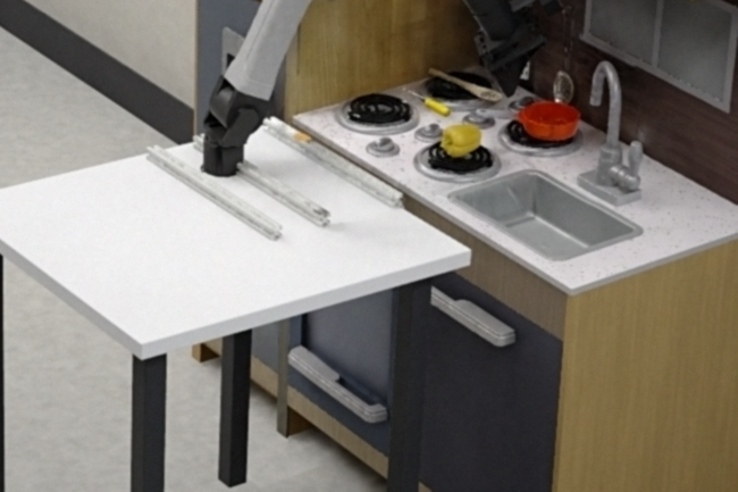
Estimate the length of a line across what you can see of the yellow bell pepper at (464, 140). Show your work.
Actual size ≈ 5.9 cm
Edges: (441, 140), (480, 140)
Size in the image = 480 - 441 = 39 px
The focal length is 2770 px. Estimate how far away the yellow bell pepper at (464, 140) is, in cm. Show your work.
Depth = focal length × actual size / size in the image = 2770 × 5.9 / 39 = 419.1 cm
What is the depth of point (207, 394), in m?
4.827
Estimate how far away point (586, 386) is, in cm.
404.2
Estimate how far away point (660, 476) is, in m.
4.229
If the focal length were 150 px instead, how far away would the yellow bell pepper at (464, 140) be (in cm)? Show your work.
Depth = focal length × actual size / size in the image = 150 × 5.9 / 39 = 22.7 cm
